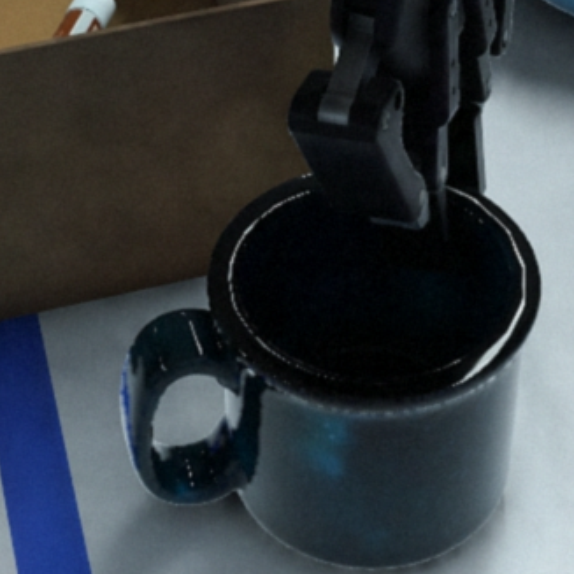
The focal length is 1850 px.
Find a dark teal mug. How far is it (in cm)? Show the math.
Pixel: (316, 427)
Opposite edges: (146, 326), (517, 394)
Size in pixels = √((517 − 146)² + (394 − 326)²) = 377 px
Physical size ≈ 11.7 cm
Depth = focal length × physical size / size in pixels = 1850 × 11.7 / 377 = 57.4 cm
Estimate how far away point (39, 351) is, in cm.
68.3
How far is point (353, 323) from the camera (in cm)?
65.2
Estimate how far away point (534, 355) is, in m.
0.673
